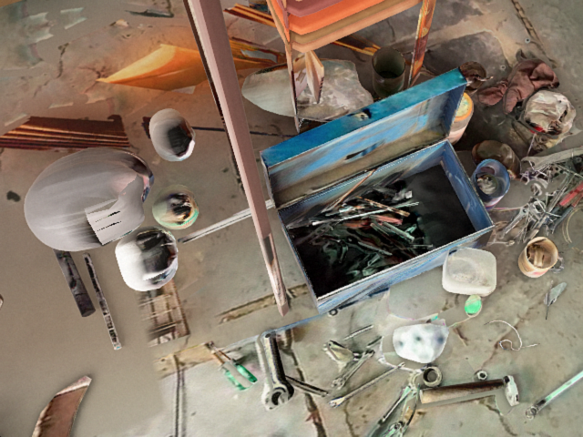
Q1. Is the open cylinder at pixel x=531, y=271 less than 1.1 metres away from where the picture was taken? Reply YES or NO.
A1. NO.

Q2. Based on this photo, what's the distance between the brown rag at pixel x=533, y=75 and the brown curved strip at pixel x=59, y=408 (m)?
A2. 1.70 metres.

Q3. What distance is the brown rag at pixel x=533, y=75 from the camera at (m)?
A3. 2.37 metres.

